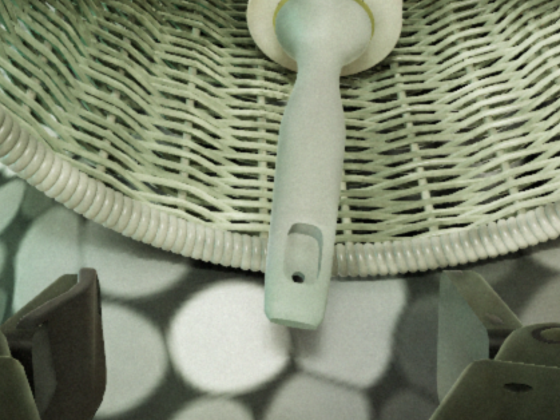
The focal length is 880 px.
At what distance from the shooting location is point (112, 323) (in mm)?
316

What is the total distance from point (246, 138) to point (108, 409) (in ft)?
0.382

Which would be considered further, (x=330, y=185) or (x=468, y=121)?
(x=468, y=121)

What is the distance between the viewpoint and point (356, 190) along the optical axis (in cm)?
34.3

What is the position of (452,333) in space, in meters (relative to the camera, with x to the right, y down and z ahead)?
(0.026, 0.019, 0.133)

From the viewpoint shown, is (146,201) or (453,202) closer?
(146,201)

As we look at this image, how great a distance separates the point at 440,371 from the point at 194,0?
0.263 m

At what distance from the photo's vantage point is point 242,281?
0.324 metres

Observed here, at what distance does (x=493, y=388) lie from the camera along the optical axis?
7.3 centimetres

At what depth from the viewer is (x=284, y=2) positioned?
1.112 feet

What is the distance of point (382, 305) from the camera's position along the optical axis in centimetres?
32.8

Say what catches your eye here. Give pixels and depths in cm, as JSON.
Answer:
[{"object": "lint roller", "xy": [328, 27], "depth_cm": 33.0}]

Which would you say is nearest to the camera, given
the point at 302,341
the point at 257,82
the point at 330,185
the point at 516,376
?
the point at 516,376

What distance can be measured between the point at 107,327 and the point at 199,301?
34 millimetres

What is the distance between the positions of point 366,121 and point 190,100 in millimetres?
74

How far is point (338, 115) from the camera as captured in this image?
1.028ft

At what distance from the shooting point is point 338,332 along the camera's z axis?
322mm

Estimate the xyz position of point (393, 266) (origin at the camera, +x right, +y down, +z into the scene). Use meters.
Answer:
(0.042, 0.021, 0.323)
